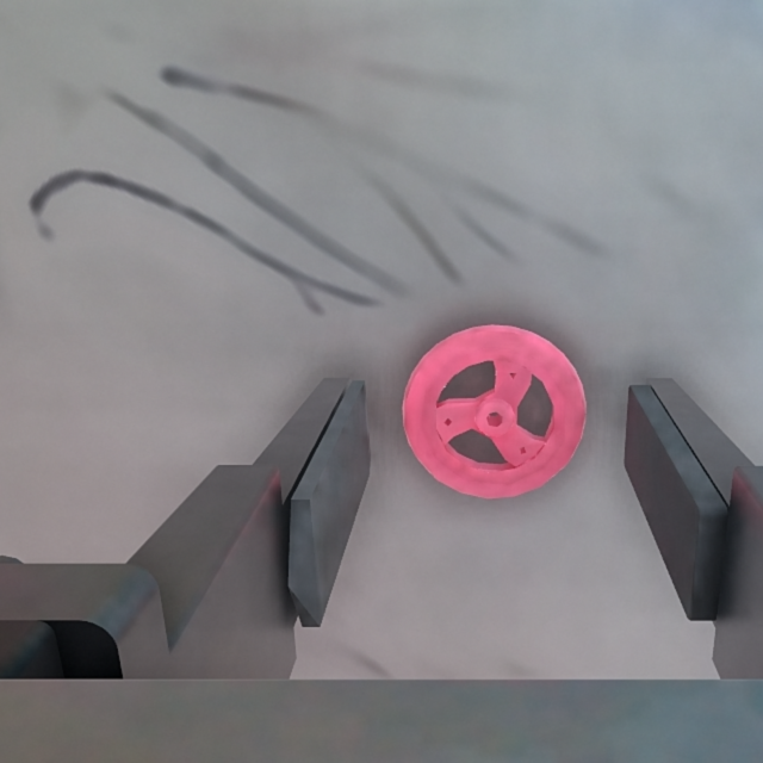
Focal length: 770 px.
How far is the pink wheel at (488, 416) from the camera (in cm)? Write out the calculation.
Physical size: about 3.0 cm
Edges: (431, 474), (557, 348)
Size in pixels = sqrt((557 - 431)^2 + (474 - 348)^2) = 178 px
Depth = focal length * physical size / size in pixels = 770 * 3.0 / 178 = 13.0 cm
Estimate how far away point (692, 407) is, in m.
0.109
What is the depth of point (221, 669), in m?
0.062
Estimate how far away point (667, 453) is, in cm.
9.6
